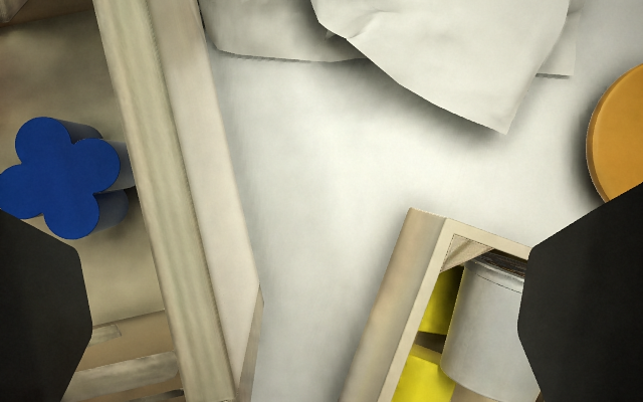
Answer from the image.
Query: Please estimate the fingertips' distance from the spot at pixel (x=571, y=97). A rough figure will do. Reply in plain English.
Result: Approximately 24 cm.
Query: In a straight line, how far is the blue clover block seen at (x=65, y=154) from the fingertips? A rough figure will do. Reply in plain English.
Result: Something like 17 cm.
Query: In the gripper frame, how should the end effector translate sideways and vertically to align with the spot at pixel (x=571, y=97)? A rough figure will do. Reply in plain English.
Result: To center the spot at pixel (x=571, y=97) on the tool axis, the gripper moves 11 cm to the right and 5 cm down.
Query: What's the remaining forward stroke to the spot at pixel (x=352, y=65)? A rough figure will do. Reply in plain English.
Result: About 21 cm, forward only.
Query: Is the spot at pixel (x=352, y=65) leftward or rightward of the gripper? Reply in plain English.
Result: The answer is right.
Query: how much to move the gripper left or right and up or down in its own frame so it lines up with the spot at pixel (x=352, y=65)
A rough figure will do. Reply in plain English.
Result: The sideways and vertical offset from the gripper's axis to the spot at pixel (x=352, y=65) is 1 cm to the right and 3 cm down.
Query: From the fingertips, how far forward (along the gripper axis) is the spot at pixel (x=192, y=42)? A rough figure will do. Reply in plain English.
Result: 15 cm ahead.
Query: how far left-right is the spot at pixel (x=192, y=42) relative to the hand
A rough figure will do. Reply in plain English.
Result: Looks like 4 cm to the left.
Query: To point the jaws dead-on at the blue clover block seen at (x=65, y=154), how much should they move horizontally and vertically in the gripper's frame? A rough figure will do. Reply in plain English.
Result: You'd move 8 cm to the left and 4 cm down.
